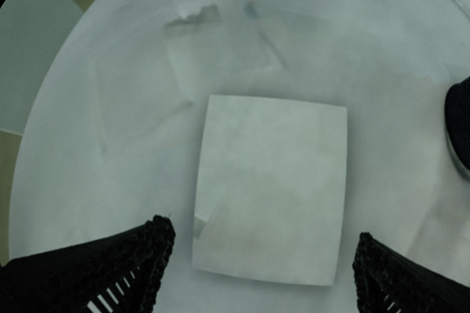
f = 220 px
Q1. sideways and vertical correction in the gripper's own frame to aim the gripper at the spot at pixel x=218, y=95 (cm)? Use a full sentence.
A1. Aligning the claw with the spot at pixel x=218, y=95 in gripper coordinates takes 2.8cm left and 6.0cm up.

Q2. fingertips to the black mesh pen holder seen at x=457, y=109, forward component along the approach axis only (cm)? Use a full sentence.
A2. Measured along the approach axis, the fingertips are short of the black mesh pen holder seen at x=457, y=109 by 4.9cm.

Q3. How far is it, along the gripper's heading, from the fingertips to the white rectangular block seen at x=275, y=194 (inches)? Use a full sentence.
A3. Projected onto the approach axis, the distance from the fingertips to the white rectangular block seen at x=275, y=194 comes to 0.8in.

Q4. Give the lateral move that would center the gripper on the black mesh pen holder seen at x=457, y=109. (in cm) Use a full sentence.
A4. The TCP must translate sideways to align with the black mesh pen holder seen at x=457, y=109, by 13.7cm right.

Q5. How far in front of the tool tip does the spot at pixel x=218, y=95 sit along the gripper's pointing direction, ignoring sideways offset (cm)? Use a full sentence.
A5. Moving straight along its axis, the tool tip reaches the level of the spot at pixel x=218, y=95 after 4.5cm.

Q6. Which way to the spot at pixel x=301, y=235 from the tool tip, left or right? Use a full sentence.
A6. Relative to the gripper, the spot at pixel x=301, y=235 is on the right.

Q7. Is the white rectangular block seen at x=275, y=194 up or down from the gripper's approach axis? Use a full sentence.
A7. For pointing at the white rectangular block seen at x=275, y=194, the required vertical shift in the gripper frame is up.

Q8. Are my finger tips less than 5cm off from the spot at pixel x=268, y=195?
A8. Yes.

